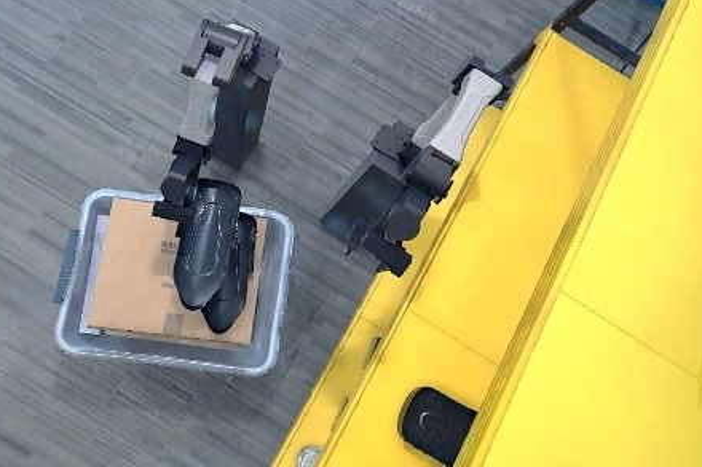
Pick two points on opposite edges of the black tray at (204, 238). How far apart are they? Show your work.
Actual size ≈ 32.7 cm
Endpoints: (194, 310), (214, 178)
Apparent size = √((214 - 194)² + (310 - 178)²) = 134 px
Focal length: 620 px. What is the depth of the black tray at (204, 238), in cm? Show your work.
Distance from the camera = focal length · actual size / apparent size = 620 · 32.7 / 134 = 151.3 cm
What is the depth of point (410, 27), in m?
2.630
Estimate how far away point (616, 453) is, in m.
0.807
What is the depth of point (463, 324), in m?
1.545
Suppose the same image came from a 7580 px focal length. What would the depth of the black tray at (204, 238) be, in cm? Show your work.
Distance from the camera = focal length · actual size / apparent size = 7580 · 32.7 / 134 = 1849.7 cm
